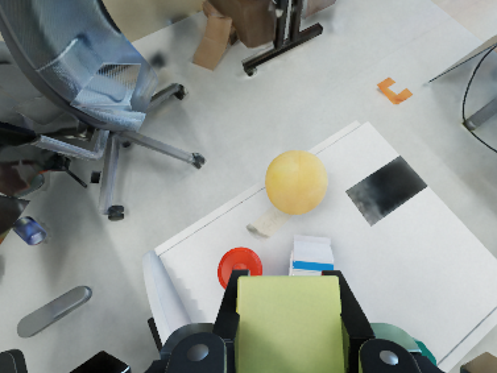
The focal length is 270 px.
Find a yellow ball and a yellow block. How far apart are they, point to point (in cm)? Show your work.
Yellow ball: at (294, 190), depth ~ 25.3 cm
Yellow block: at (295, 335), depth ~ 7.3 cm
Gap in the image plane ~ 2.7 cm
Depth gap = 25.3 - 7.3 = 18.0 cm
Total distance = sqrt(gap in the image plane**2 + depth gap**2) = sqrt(2.7**2 + 18.0**2) = 18.2 cm
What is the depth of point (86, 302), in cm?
100.6
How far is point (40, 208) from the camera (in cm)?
113.5
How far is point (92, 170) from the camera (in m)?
1.20
